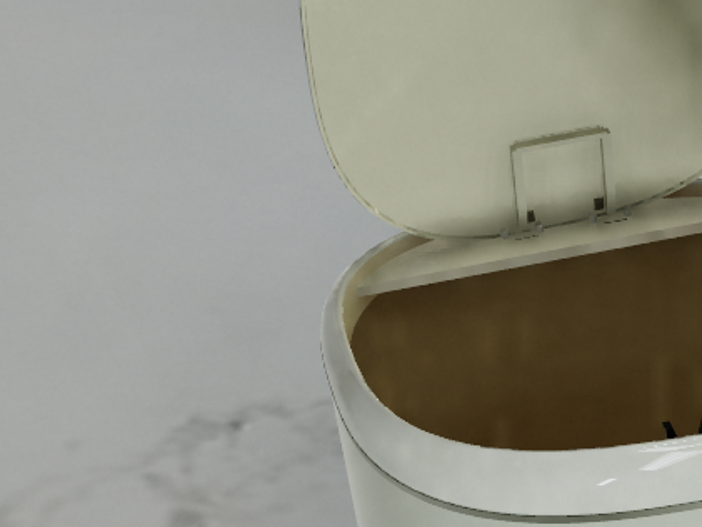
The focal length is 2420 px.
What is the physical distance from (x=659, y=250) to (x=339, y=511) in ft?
0.556

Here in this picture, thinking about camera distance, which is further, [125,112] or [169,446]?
[125,112]

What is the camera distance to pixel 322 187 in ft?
3.107

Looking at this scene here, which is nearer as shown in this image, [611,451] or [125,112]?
[611,451]

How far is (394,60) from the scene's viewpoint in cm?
56.6

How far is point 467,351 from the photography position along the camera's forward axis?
61.8 cm

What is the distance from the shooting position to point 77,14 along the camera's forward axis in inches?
45.38

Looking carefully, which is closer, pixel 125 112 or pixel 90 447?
pixel 90 447

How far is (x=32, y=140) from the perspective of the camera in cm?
102.3

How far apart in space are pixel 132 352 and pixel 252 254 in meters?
0.077

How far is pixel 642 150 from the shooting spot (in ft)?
1.938

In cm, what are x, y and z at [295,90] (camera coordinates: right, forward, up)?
(-2.4, 103.7, 7.4)

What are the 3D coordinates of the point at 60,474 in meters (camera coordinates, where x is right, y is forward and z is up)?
(-0.093, 0.779, -0.068)

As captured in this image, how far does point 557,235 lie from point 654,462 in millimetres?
118

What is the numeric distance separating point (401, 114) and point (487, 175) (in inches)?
1.14

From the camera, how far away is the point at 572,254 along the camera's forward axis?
0.584m

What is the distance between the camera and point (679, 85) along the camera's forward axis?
1.914 ft

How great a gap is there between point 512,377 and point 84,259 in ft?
1.071

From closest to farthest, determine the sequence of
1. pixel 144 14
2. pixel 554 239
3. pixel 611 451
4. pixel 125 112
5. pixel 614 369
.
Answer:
1. pixel 611 451
2. pixel 554 239
3. pixel 614 369
4. pixel 125 112
5. pixel 144 14

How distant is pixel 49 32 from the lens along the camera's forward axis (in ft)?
3.725

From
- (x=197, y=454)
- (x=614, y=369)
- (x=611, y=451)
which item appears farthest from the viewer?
(x=197, y=454)

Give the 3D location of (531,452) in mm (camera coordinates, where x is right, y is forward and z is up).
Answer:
(36, 485, -38)

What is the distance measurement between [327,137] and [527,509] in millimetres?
123
